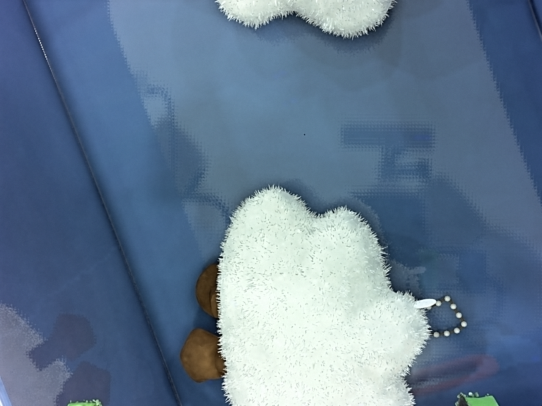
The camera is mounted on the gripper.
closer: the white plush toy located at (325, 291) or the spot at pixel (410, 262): The white plush toy located at (325, 291).
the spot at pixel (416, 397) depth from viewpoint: 0.23 m.
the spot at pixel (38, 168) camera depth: 0.22 m.
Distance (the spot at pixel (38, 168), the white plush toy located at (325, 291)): 0.12 m.
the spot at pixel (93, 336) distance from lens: 0.21 m.
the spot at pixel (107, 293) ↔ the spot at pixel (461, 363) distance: 0.14 m.
